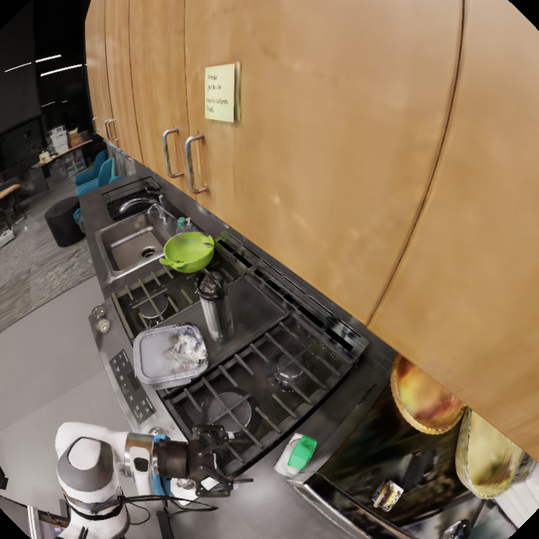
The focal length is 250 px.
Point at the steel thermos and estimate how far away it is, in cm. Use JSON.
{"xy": [217, 325], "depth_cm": 64.2}
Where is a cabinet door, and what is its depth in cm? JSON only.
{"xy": [100, 48], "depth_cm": 65.5}
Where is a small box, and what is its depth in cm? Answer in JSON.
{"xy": [391, 493], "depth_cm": 23.7}
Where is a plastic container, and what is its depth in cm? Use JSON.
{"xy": [175, 370], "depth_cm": 56.6}
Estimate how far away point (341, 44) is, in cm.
13.9
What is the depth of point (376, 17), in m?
0.10
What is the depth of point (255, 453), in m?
0.48
